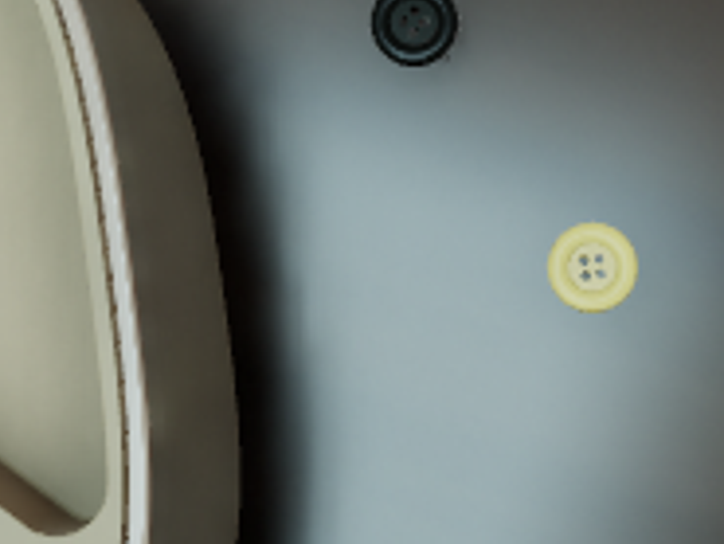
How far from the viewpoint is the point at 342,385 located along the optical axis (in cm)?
16.4

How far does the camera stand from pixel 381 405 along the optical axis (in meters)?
0.163

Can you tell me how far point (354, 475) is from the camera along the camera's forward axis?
163 mm

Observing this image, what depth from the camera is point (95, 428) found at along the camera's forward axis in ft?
0.438

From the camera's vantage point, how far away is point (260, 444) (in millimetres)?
165

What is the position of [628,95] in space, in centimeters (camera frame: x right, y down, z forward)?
(3.3, -2.2, 16.2)

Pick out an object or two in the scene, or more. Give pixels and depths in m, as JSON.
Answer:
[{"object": "yellow button", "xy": [628, 264], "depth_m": 0.157}]

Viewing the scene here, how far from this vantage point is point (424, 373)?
0.534 ft

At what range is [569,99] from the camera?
0.536ft

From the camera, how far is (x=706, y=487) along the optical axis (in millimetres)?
155

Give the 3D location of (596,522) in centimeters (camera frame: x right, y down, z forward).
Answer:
(2.9, 3.1, 15.7)
